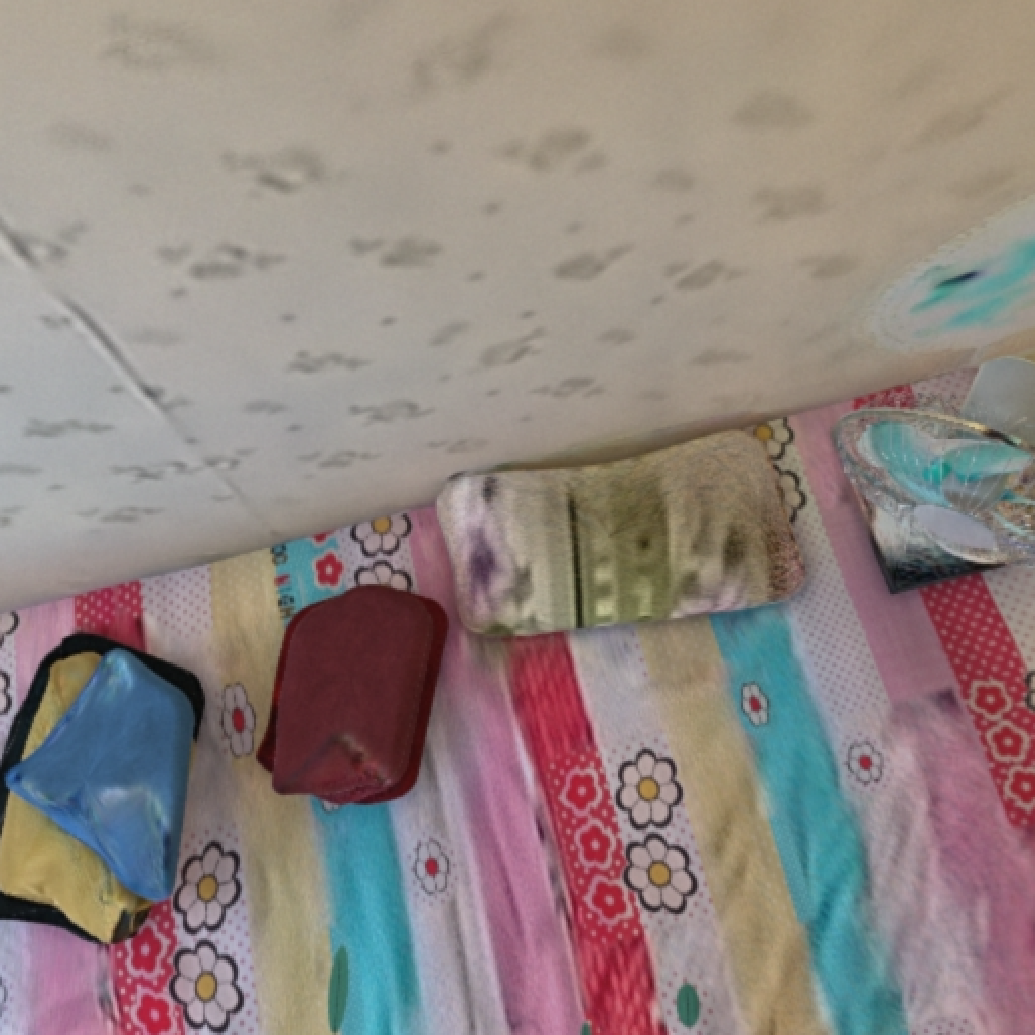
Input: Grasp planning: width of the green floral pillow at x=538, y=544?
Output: Best guess: 0.23 m.
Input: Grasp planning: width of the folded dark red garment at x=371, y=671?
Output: Best guess: 0.18 m.
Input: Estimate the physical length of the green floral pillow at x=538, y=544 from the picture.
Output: 0.48 m end to end.
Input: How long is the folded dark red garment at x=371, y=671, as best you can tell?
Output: Around 0.29 m long.
